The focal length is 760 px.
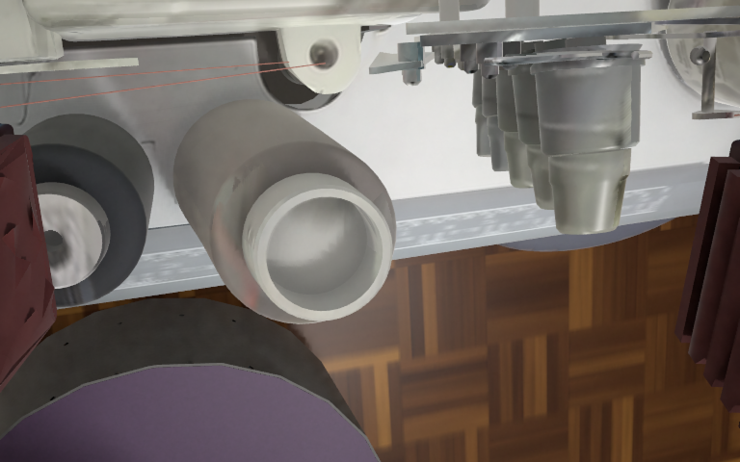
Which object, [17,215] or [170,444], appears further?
[170,444]

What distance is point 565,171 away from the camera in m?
0.167

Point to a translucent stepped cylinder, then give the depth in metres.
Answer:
[596,176], 0.163 metres

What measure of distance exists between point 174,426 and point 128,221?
0.655 m

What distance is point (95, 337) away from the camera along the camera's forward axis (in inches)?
37.85

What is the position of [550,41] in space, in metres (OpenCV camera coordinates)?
(0.046, -0.048, 0.193)

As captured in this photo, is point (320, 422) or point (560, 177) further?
point (320, 422)

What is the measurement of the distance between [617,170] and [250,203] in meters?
0.117

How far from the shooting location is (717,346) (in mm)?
72

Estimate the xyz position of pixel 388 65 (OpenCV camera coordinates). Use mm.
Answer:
(3, -30, 138)

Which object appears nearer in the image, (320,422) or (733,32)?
(733,32)

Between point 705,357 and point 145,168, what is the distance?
289 mm

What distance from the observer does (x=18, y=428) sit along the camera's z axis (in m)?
0.817

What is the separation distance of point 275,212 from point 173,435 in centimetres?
71.7

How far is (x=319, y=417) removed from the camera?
916 mm

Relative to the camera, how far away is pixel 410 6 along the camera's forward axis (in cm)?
28.7

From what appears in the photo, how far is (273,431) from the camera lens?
35.54 inches

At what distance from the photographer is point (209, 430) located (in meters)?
0.880

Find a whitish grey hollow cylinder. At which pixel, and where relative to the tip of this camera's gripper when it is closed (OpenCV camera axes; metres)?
[233, 170], offset (-0.044, -0.020, 0.165)
